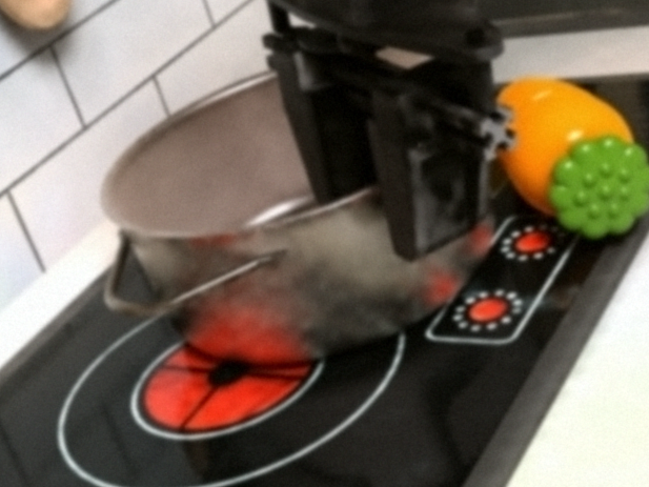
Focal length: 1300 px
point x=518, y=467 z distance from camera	32.2 cm.
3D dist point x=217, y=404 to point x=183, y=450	2.1 cm.
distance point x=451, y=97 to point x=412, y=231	3.7 cm.
